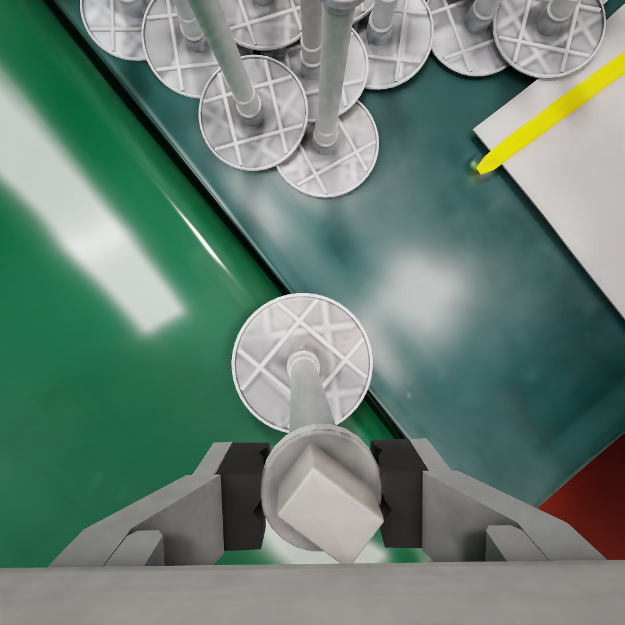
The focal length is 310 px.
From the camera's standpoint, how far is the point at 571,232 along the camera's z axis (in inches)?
10.76

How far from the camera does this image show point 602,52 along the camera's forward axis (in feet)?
0.898

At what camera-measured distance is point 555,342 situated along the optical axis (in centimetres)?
28.2

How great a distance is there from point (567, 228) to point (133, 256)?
0.375m

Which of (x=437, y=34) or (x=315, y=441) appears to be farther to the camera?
(x=437, y=34)

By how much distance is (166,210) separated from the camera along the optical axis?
0.253 meters

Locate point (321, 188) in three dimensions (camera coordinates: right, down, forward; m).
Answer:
(0.008, -0.110, 0.273)

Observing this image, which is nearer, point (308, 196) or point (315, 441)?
point (315, 441)

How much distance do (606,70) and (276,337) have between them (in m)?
0.373

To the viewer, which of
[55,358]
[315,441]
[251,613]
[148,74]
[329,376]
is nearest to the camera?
[251,613]

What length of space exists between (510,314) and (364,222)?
0.519ft

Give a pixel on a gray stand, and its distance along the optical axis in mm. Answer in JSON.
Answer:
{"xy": [310, 505], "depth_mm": 60}

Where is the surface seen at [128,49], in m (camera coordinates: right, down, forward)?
(-0.162, -0.231, 0.270)

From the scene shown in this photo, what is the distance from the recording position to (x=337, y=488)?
0.060 meters

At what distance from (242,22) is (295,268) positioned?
213mm

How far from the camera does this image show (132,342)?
252 millimetres

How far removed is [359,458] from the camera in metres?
0.071

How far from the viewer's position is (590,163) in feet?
0.898

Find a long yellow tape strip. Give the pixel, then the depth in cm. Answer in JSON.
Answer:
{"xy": [572, 103], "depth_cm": 27.2}
